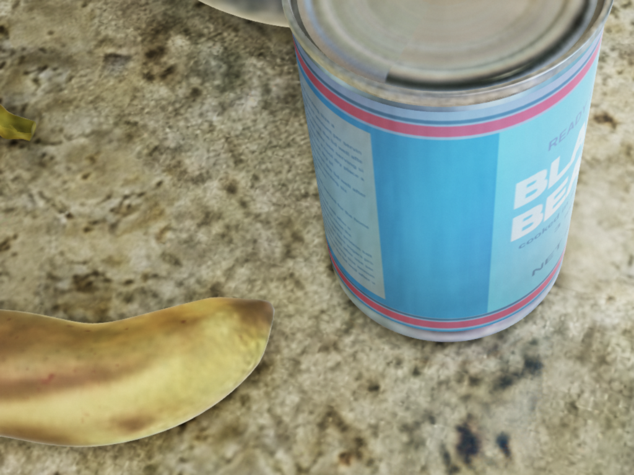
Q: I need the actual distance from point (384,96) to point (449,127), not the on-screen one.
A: Around 1.6 cm.
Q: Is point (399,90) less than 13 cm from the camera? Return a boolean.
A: False
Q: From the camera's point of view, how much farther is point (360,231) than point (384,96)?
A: Around 5.5 cm.
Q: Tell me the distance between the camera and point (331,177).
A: Around 27.8 cm.
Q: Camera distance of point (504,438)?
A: Around 30.4 cm.
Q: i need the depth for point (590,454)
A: Around 29.9 cm.
